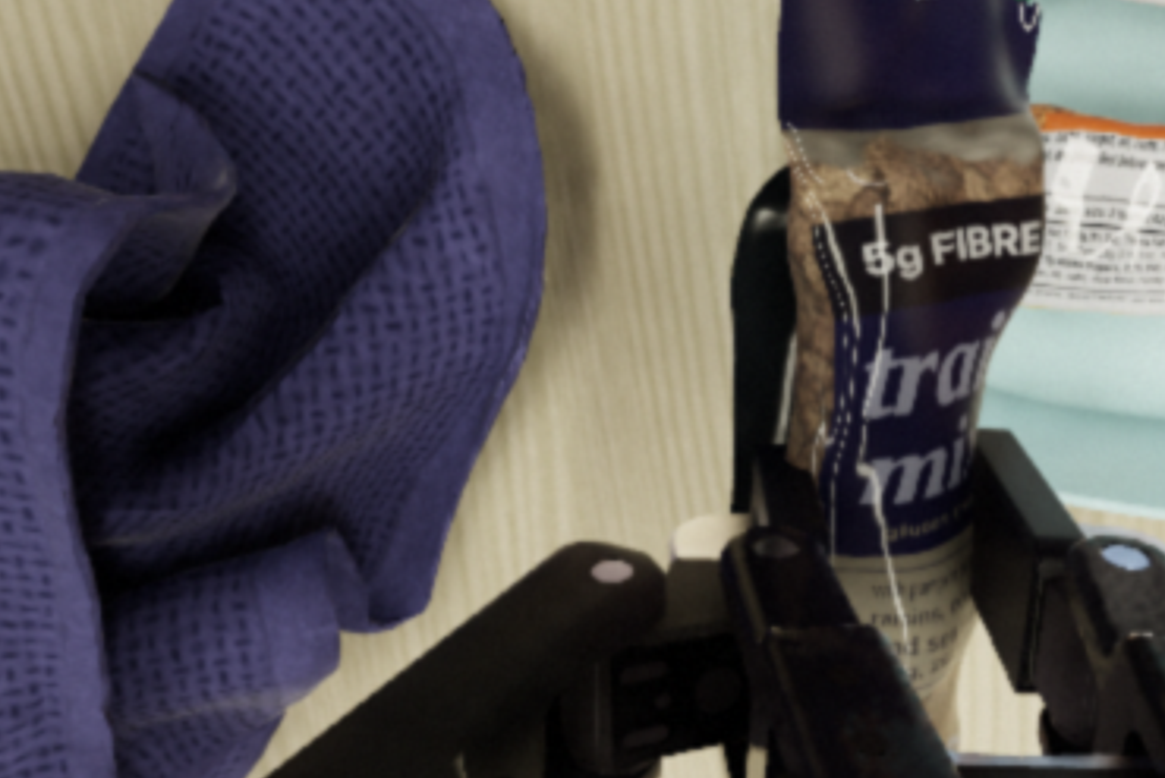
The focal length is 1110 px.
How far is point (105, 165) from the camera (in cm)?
25.2
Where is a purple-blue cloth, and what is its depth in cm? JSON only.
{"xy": [250, 411], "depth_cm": 23.0}
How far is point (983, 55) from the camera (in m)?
0.144
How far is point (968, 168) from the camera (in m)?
0.142
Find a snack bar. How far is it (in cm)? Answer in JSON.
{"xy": [914, 253], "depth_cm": 13.8}
